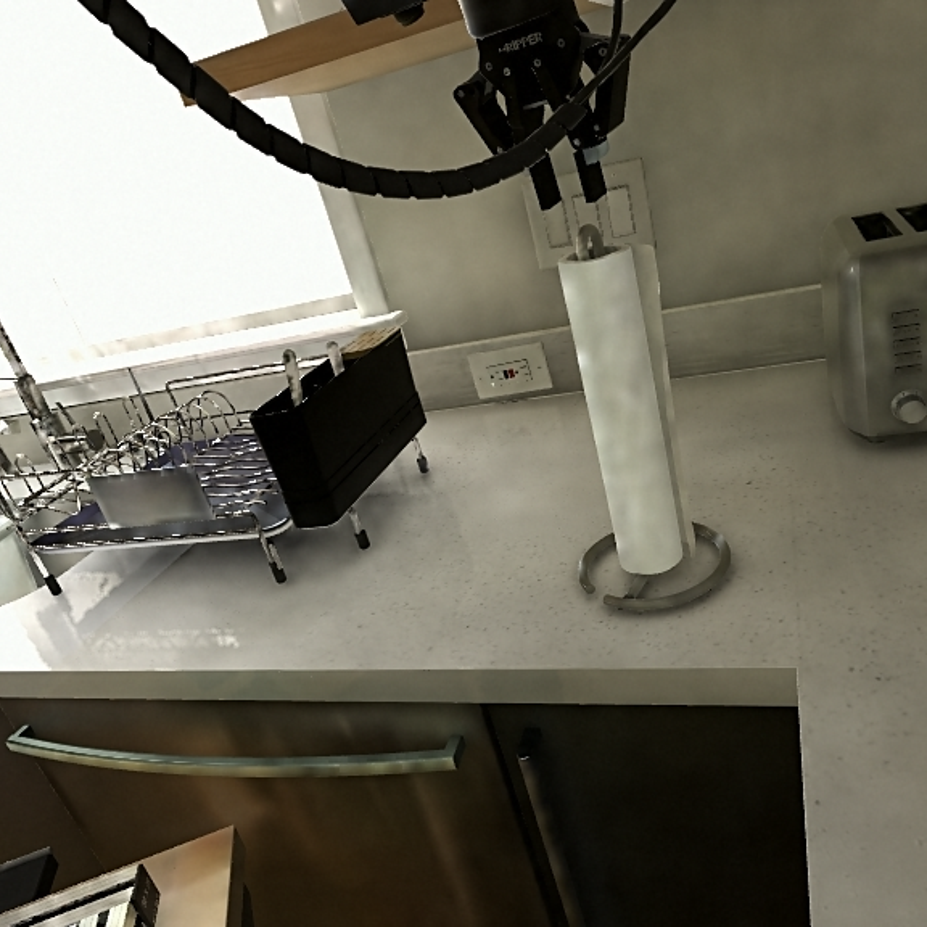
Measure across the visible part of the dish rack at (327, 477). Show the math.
Physical size ~ 49.6 cm
Edges: (19, 533), (416, 434)
Apparent size = sqrt((416 - 19)**2 + (533 - 434)**2) = 409 px
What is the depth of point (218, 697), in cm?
77.1
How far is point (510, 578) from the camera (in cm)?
77.2
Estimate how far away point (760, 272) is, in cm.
107.5
